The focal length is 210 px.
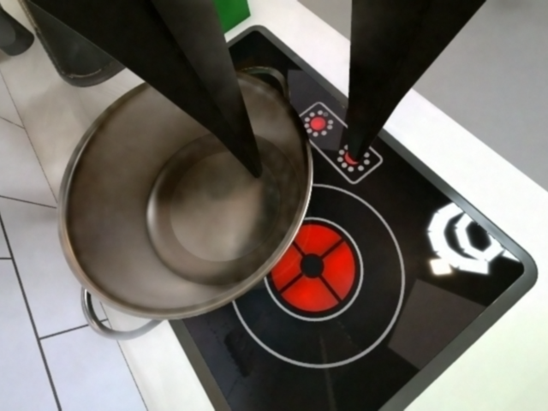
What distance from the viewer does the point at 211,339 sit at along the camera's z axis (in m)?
0.125

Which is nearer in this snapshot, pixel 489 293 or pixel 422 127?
pixel 489 293

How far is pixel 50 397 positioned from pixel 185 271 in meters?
0.071

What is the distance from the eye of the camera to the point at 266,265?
0.079 metres

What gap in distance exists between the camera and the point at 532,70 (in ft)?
0.833

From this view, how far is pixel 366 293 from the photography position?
117 mm

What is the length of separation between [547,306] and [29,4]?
532 millimetres

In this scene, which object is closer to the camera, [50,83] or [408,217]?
[408,217]

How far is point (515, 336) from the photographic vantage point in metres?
0.102

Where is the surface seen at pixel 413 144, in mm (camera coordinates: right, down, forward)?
(98, -43, 139)

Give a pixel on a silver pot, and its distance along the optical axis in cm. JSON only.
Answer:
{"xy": [120, 208], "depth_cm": 13.1}

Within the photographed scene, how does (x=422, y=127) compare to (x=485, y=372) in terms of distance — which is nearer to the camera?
(x=485, y=372)

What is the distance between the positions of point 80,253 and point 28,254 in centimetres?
6.9

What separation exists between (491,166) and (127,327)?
259 millimetres

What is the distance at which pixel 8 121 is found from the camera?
0.193 meters

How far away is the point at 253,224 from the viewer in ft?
0.452

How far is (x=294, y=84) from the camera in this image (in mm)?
164

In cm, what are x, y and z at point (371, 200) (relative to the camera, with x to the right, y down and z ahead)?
(6.4, -0.3, 13.0)
